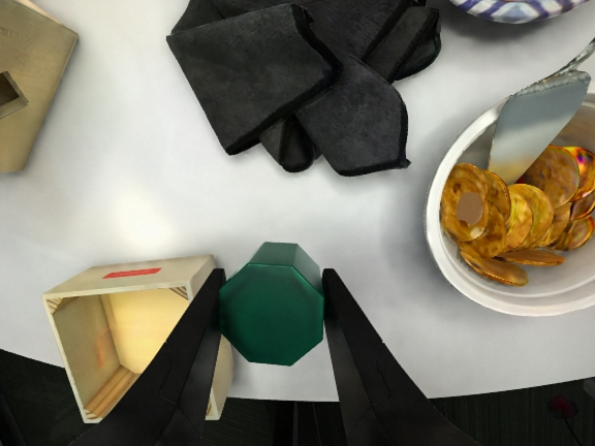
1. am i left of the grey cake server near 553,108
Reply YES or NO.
YES
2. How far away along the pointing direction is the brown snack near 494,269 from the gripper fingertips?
2.6 inches
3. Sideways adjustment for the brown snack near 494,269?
Right by 6.7 inches
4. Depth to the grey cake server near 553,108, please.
7.1 inches
